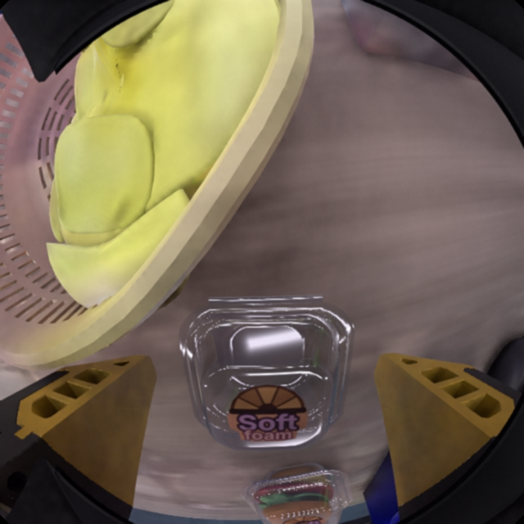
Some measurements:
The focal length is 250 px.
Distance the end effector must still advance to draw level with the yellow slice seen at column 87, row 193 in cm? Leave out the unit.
1.5
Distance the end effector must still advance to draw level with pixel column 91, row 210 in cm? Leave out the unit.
1.1
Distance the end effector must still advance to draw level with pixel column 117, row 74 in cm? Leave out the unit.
2.9
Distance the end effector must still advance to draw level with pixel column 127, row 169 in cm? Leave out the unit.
0.9
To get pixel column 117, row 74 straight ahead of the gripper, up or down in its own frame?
up
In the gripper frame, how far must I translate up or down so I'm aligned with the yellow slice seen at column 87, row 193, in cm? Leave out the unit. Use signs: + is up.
6.9
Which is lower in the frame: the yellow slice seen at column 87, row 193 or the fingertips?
The fingertips.
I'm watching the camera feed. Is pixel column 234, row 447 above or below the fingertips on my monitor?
Below.
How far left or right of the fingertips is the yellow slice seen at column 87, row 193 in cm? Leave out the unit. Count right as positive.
-6.9
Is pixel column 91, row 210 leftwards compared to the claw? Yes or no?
Yes.
